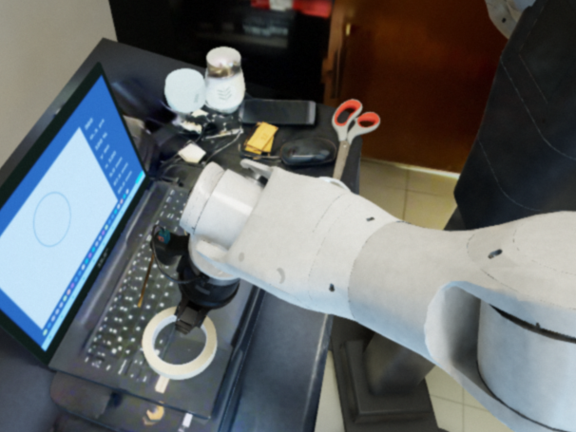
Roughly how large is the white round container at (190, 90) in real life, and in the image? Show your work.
Actual size ≈ 9.0 cm
Edges: (183, 69), (186, 112)
Apparent size = √((186 - 183)² + (112 - 69)²) = 43 px
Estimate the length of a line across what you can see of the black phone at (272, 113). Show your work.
Actual size ≈ 15.8 cm
Edges: (238, 113), (315, 113)
Apparent size = 315 - 238 = 77 px
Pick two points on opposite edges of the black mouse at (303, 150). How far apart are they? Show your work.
Actual size ≈ 10.7 cm
Edges: (280, 150), (336, 150)
Apparent size = 336 - 280 = 56 px
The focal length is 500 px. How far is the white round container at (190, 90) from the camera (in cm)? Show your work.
Depth = focal length · actual size / apparent size = 500 · 9.0 / 43 = 104.7 cm
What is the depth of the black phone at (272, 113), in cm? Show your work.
Depth = focal length · actual size / apparent size = 500 · 15.8 / 77 = 102.6 cm
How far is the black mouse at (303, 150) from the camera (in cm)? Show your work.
Depth = focal length · actual size / apparent size = 500 · 10.7 / 56 = 95.5 cm
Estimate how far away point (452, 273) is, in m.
0.286
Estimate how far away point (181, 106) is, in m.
1.011
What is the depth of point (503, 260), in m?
0.264
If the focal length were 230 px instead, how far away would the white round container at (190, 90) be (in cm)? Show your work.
Depth = focal length · actual size / apparent size = 230 · 9.0 / 43 = 48.1 cm
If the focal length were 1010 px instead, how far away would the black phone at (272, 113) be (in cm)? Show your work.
Depth = focal length · actual size / apparent size = 1010 · 15.8 / 77 = 207.2 cm
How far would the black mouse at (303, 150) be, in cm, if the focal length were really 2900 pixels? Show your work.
Depth = focal length · actual size / apparent size = 2900 · 10.7 / 56 = 554.1 cm
